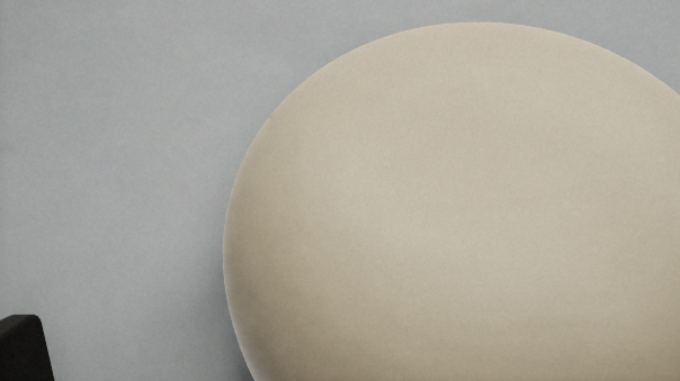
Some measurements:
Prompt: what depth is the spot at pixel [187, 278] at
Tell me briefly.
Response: Its depth is about 13.0 cm.

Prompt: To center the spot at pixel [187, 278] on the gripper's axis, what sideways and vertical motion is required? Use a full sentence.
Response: It's 4.2 cm left and 1.4 cm down in the gripper's frame.

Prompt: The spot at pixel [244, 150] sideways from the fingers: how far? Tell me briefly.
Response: Estimate: 3.5 cm left.

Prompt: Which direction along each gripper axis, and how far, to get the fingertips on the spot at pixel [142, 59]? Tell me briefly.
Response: Travel 5.7 cm left, 0.7 cm up and 8.1 cm forward.

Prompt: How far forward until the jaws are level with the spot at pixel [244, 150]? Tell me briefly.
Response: Approximately 6.0 cm.

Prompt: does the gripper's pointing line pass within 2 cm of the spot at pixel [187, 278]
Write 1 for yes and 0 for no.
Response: 0

